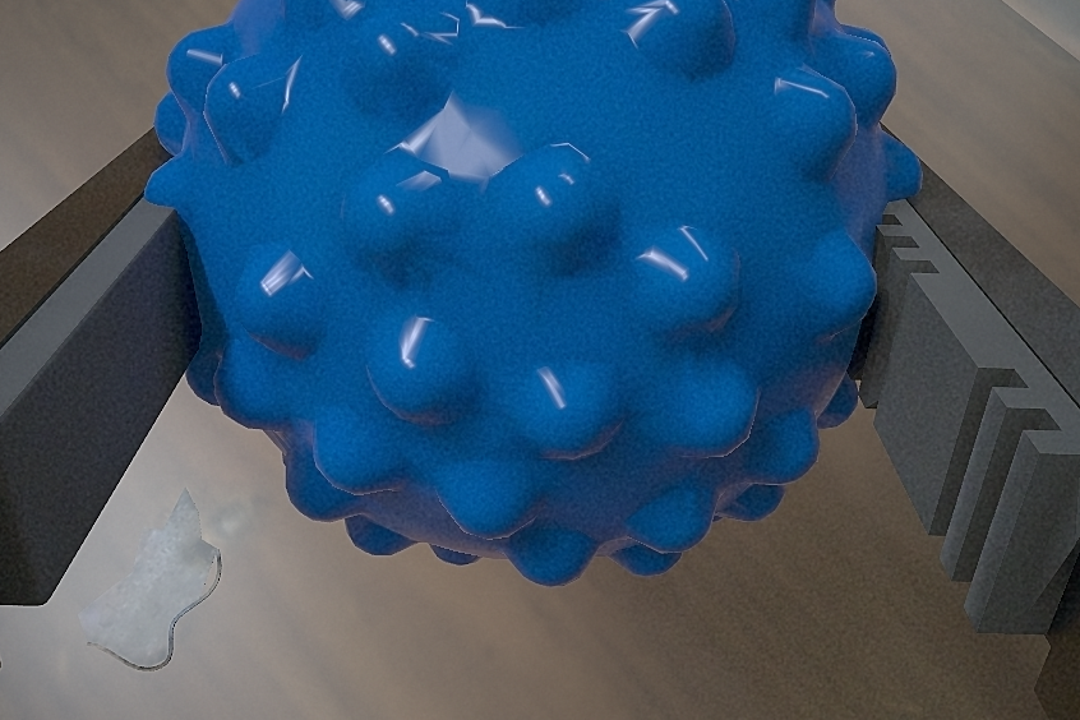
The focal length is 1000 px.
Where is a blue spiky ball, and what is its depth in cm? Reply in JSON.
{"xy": [532, 185], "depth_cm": 5.6}
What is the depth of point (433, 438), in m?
0.064
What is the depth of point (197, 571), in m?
0.169
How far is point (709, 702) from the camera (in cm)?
16.5
